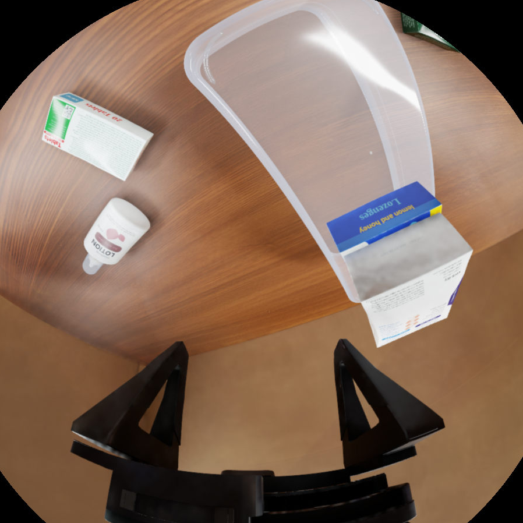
fingertips to the clear plastic container at (278, 56) along approach axis:
3.2 cm.
the white small bottle at (126, 221) sideways distance from gripper:
14.8 cm to the left.
the white box at (84, 131) horizontal side vs hand:
Left.
the surface at (222, 289) horizontal side vs hand:
Left.
side offset from the fingertips to the clear plastic container at (278, 56):
0.8 cm to the right.
